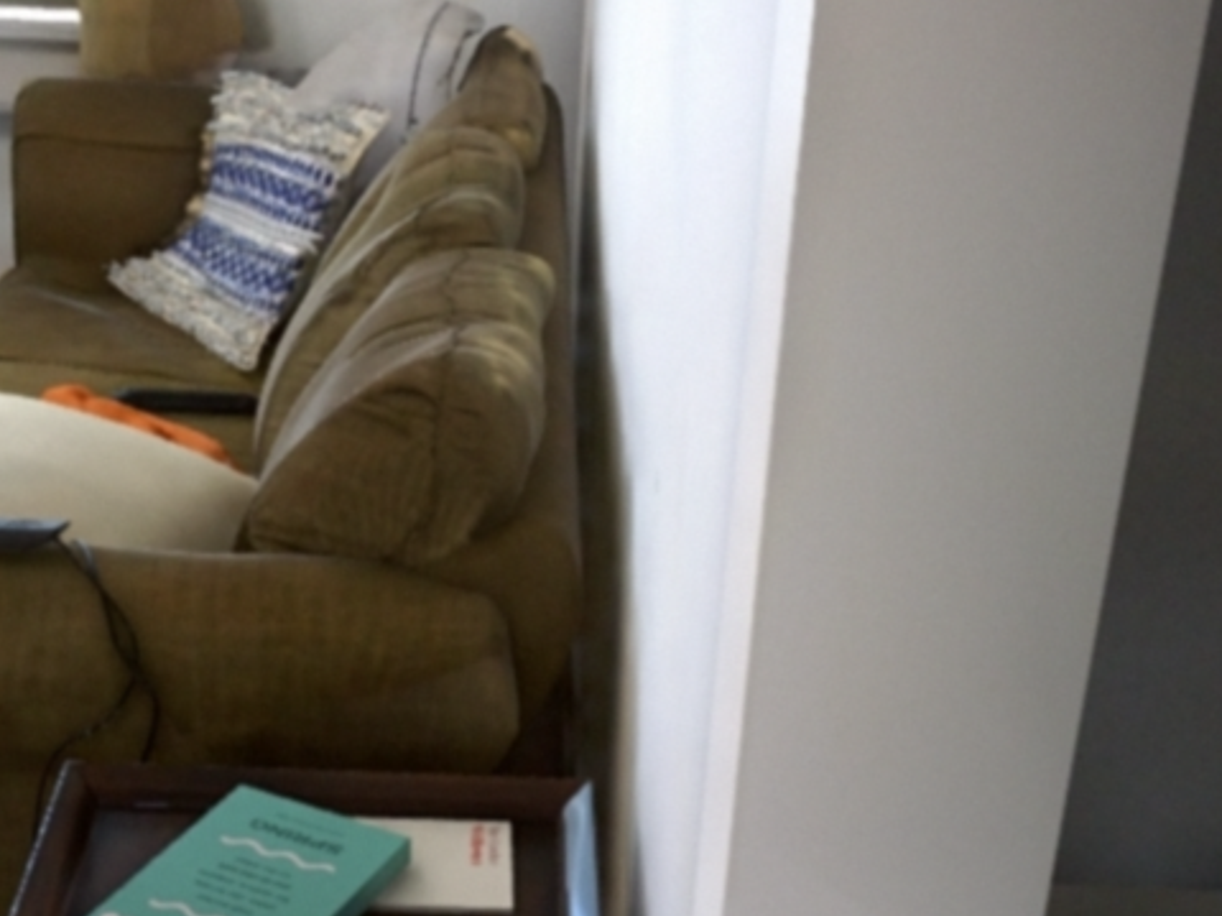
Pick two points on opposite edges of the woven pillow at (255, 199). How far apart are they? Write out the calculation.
Real span ≈ 39.0 cm
Edge pixels: (181, 327), (306, 112)
Span in pixels = √((306 − 181)² + (327 − 112)²) = 249 px
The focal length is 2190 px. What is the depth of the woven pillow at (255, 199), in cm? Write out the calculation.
Depth = focal length × real span ÷ span in pixels = 2190 × 39.0 ÷ 249 = 343.0 cm
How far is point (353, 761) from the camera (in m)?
1.992
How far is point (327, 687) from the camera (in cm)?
196.2
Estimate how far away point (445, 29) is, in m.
3.358
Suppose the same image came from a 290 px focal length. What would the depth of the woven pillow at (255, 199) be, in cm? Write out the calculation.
Depth = focal length × real span ÷ span in pixels = 290 × 39.0 ÷ 249 = 45.4 cm
